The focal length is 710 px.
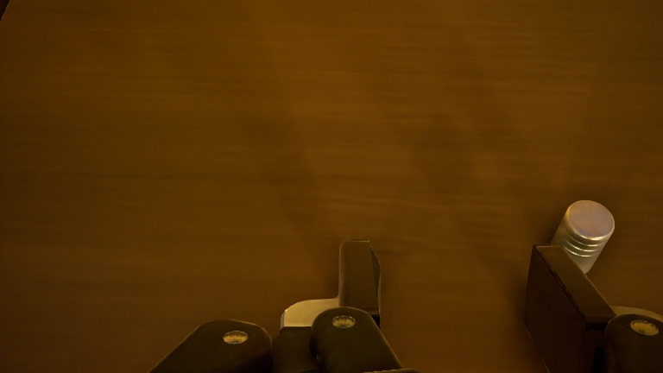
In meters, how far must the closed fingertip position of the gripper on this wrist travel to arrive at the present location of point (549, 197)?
0.04

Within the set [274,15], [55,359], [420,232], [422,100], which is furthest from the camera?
[274,15]

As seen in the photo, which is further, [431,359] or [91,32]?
[91,32]

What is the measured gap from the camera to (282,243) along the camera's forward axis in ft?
0.61

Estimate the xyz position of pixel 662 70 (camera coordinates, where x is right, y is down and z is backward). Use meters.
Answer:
(0.106, -0.037, -0.227)

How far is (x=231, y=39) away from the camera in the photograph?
232 mm

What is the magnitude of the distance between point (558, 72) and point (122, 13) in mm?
145

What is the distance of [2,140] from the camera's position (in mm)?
205

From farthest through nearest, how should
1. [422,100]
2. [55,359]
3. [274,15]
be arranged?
[274,15], [422,100], [55,359]

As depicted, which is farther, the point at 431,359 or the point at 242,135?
the point at 242,135

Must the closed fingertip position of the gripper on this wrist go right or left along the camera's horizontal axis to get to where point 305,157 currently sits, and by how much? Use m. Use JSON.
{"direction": "left", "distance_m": 0.035}

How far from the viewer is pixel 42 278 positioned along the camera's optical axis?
17.8cm

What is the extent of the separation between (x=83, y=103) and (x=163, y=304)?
0.07 metres

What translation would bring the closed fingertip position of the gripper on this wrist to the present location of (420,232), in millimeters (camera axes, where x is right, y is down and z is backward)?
(-4, -10, -17)

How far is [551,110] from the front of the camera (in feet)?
0.71

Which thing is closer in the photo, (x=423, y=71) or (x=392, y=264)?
(x=392, y=264)

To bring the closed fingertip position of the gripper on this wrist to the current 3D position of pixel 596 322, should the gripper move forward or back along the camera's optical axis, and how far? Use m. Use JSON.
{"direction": "back", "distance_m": 0.039}

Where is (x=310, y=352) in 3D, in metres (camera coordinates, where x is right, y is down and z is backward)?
(-0.004, 0.029, -0.123)

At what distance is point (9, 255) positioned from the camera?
0.597 feet

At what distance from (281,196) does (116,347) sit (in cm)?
5.8

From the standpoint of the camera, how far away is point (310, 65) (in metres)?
0.23

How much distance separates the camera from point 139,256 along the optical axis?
18.3 cm

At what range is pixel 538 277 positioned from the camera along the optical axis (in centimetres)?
16.1

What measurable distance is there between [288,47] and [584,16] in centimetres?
10.2

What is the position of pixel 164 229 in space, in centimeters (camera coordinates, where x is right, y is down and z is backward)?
(-4.4, 1.1, -18.8)

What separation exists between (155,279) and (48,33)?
0.10 m

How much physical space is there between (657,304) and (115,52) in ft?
0.57
